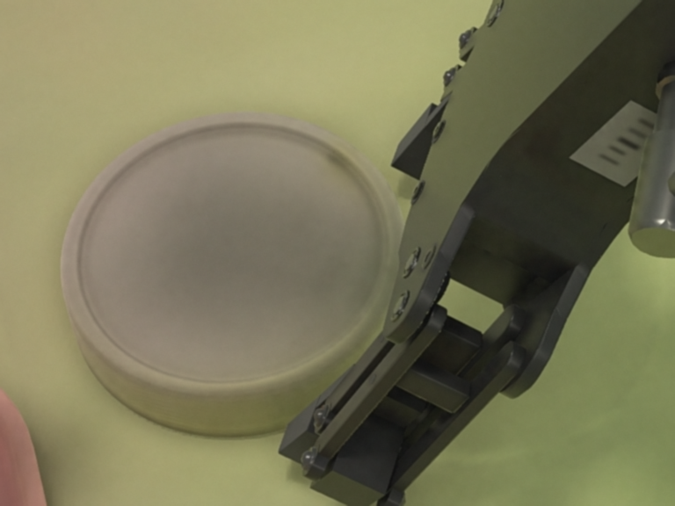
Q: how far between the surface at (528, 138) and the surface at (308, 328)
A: 100 mm.
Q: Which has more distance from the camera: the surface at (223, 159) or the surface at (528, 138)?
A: The surface at (223, 159).
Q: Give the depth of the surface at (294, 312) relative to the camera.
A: 310 mm.
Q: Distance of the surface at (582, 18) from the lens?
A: 215 mm.
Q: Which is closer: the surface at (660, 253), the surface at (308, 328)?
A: The surface at (660, 253).
